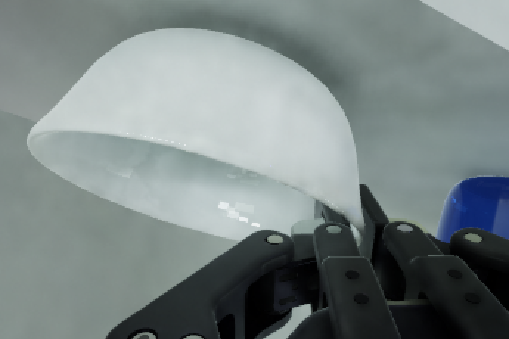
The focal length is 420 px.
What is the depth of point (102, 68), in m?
0.120
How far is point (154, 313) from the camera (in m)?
0.090
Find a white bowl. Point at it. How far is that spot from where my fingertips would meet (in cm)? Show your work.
Where the fingertips would meet: pixel (339, 206), depth: about 17.2 cm
White bowl: pixel (188, 140), depth: about 9.8 cm
Forward = object depth - fingertip depth = 9.8 - 17.2 = -7.4 cm
Right of the fingertips: about -4.7 cm
Down from the fingertips: about -1.8 cm
Total distance = sqrt(forward^2 + right^2 + down^2) = sqrt((-7.4)^2 + (-4.7)^2 + (-1.8)^2) = 8.9 cm
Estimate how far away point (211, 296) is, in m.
0.095
